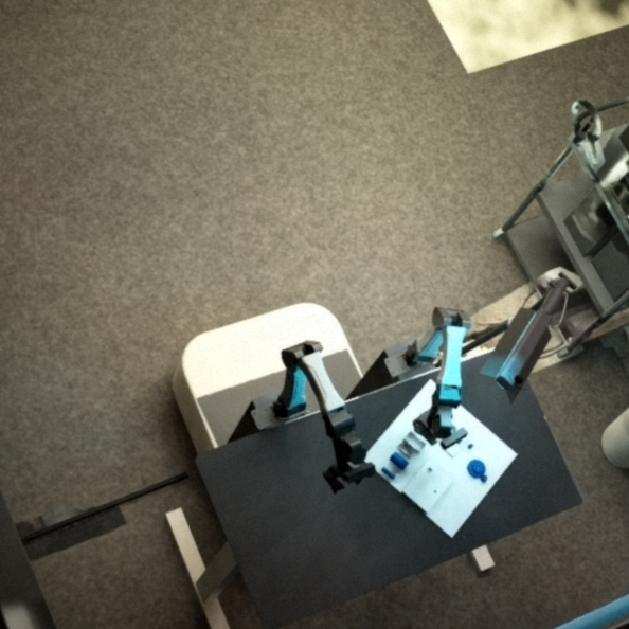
What depth does the camera see the stand seen at [517, 336] at in cm? 401cm
If I'm looking through this camera, how far away is the surface at [347, 461] in cm? 398cm
As seen in the photo, which lies farther from the camera: the surface at [521, 410] or the surface at [164, 133]? the surface at [164, 133]
The surface at [276, 133] vs the surface at [215, 375]: how much deeper into the scene is the first in cm? 81cm
Guess how far the surface at [425, 284] is from the lens. Answer in cm. 569cm
What's the depth of the surface at [149, 487] in this frame in cm? 506cm
